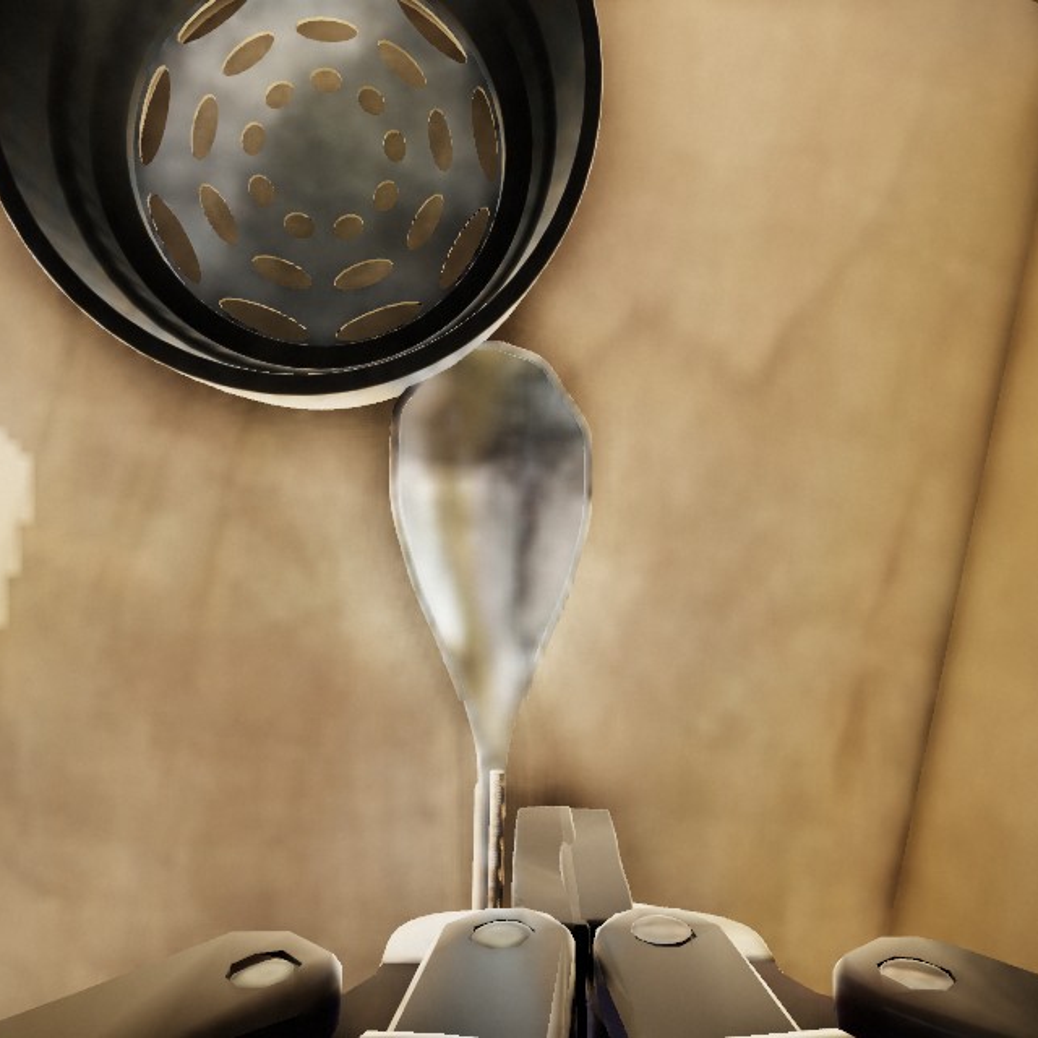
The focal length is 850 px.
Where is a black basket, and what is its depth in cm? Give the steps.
Position in the image: (25, 72)
Edges: (1, 204), (578, 204)
Size in the image = 578 − 1 = 577 px
Real size ≈ 5.8 cm
Depth = focal length × real size ÷ size in the image = 850 × 5.8 ÷ 577 = 8.5 cm
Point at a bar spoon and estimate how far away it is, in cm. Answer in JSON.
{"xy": [458, 493], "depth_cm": 11.2}
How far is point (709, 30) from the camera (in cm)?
12.1
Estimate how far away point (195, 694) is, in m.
0.11
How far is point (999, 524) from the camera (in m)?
0.12
